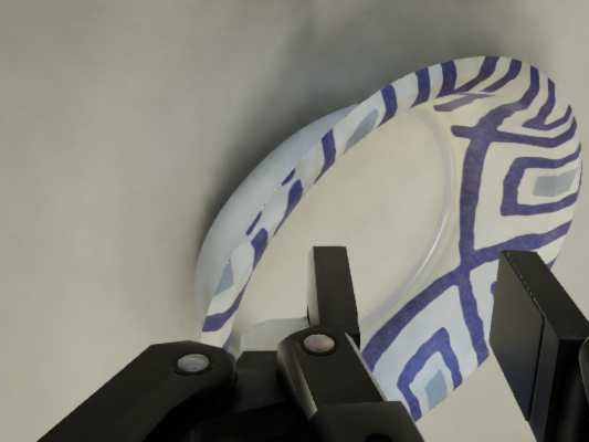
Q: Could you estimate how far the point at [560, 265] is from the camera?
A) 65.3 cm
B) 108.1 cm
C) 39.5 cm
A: C) 39.5 cm
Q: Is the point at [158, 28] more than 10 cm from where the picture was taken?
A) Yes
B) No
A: A) Yes
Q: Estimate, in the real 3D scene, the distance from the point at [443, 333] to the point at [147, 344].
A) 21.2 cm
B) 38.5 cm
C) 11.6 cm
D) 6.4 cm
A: C) 11.6 cm
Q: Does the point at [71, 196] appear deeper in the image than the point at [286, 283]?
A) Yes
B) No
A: B) No
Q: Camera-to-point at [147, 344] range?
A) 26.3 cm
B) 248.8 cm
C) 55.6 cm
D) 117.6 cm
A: A) 26.3 cm
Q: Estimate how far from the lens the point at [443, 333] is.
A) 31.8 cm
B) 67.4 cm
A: A) 31.8 cm
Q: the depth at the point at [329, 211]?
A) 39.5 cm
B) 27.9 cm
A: B) 27.9 cm
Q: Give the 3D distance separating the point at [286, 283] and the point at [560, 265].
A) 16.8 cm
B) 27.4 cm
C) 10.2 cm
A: A) 16.8 cm
